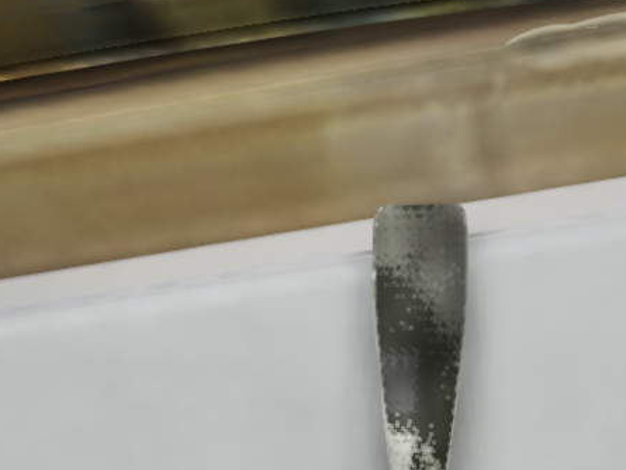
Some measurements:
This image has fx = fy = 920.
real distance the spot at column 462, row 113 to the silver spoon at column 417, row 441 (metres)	0.067
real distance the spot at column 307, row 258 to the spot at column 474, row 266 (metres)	0.032
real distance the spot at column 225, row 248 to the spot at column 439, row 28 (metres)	0.080
